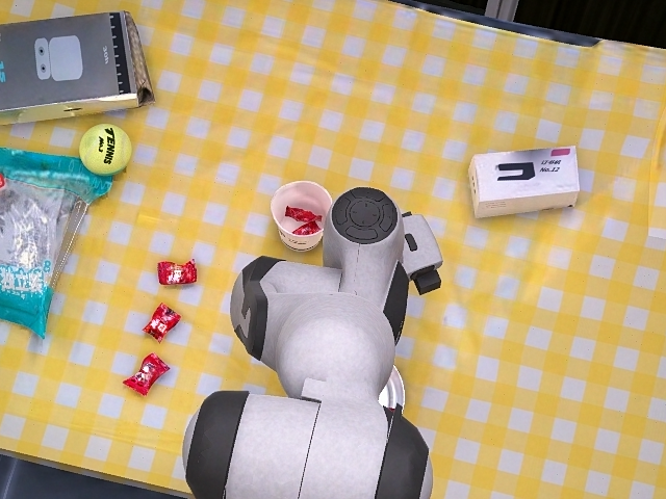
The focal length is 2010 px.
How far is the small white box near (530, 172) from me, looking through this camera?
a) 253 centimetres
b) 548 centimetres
a
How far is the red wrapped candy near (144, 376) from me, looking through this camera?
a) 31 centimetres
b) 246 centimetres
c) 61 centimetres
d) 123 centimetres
b
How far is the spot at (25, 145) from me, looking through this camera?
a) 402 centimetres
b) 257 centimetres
b
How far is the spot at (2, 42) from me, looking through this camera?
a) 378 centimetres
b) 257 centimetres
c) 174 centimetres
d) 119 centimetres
b
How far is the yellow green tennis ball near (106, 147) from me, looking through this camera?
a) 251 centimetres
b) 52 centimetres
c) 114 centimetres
a
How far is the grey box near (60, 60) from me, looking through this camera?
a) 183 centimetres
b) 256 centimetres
b
